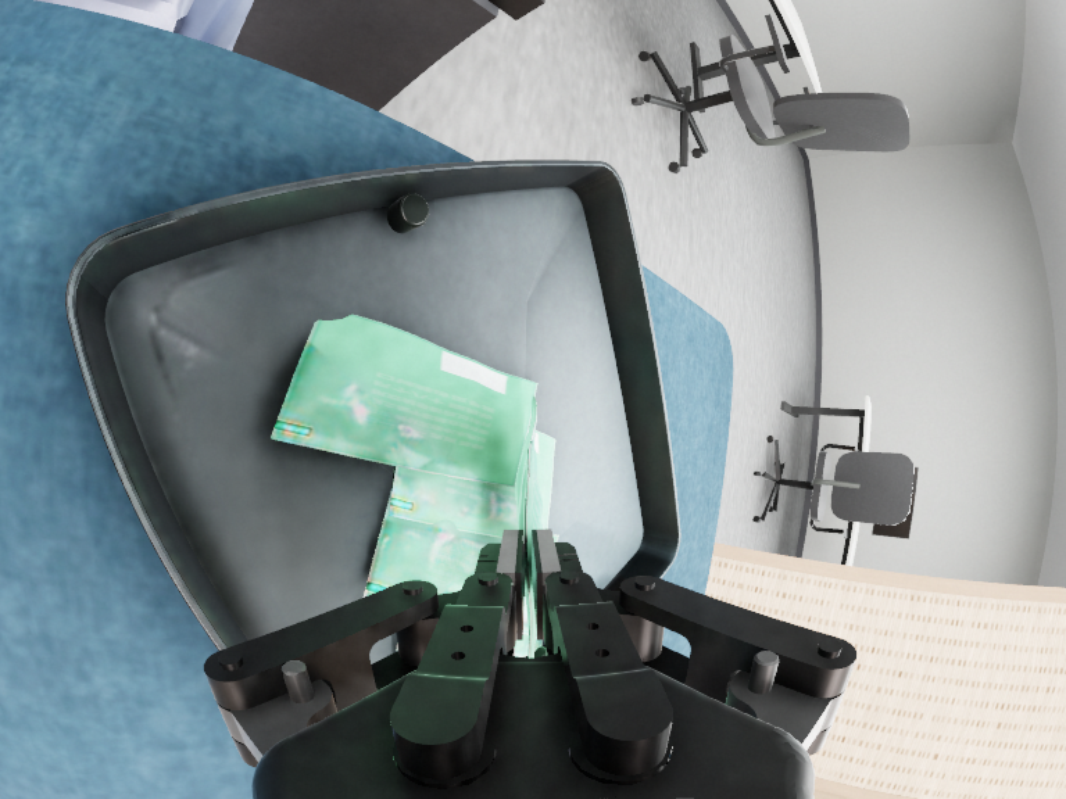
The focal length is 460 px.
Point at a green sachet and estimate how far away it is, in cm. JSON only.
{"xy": [404, 408], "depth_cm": 17.8}
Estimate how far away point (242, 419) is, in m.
0.14
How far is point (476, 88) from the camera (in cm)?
108.9
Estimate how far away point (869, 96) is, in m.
1.05
